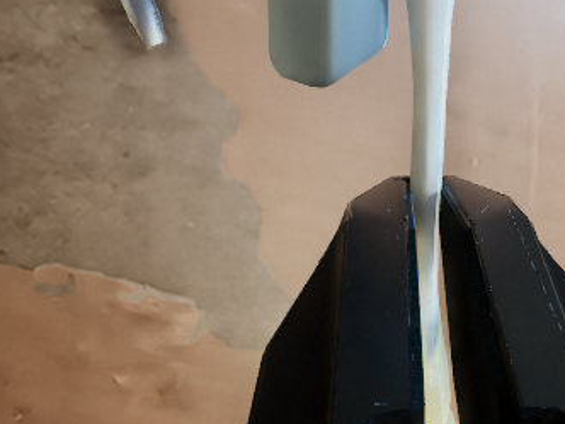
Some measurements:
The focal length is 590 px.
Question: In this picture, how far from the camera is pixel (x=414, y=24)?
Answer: 70mm

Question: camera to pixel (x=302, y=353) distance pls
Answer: 65mm

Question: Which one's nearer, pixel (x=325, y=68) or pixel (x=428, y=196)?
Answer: Pixel (x=325, y=68)

